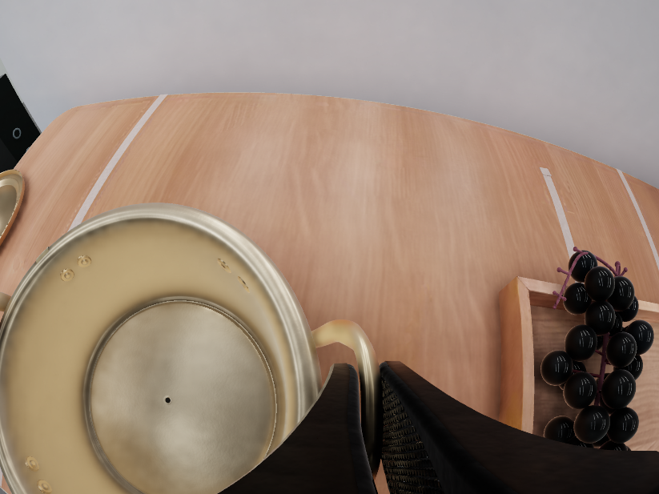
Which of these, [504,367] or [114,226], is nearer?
[114,226]

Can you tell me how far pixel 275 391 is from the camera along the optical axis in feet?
0.485

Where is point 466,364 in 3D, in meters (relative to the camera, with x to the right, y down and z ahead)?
(0.086, 0.073, 0.177)

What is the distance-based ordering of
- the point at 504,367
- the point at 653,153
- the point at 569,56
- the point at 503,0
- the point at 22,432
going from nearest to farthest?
the point at 22,432 → the point at 504,367 → the point at 503,0 → the point at 569,56 → the point at 653,153

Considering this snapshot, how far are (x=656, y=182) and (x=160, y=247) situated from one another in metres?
0.620

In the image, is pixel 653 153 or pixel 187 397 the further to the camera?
pixel 653 153

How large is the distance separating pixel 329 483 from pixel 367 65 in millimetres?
333

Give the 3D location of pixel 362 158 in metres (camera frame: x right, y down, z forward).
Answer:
(0.029, -0.077, 0.268)

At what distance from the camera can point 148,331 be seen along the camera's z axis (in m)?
0.159

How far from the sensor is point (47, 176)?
25.5 centimetres

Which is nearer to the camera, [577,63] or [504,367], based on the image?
[504,367]

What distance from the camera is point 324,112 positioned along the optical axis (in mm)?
303

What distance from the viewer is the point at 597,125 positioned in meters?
0.268

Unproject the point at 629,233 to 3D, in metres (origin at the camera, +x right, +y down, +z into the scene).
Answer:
(0.341, -0.018, 0.246)

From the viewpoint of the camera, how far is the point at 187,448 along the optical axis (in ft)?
0.417

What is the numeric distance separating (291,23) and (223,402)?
12.38 inches

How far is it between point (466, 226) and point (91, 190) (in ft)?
1.107

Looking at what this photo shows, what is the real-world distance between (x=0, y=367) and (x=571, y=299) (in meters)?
0.321

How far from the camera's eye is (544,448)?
0.028 meters

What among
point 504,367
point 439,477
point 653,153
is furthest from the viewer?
point 653,153

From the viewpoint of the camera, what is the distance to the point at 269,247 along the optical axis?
21.6cm

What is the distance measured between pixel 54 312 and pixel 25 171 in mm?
306

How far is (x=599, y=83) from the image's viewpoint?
0.741ft
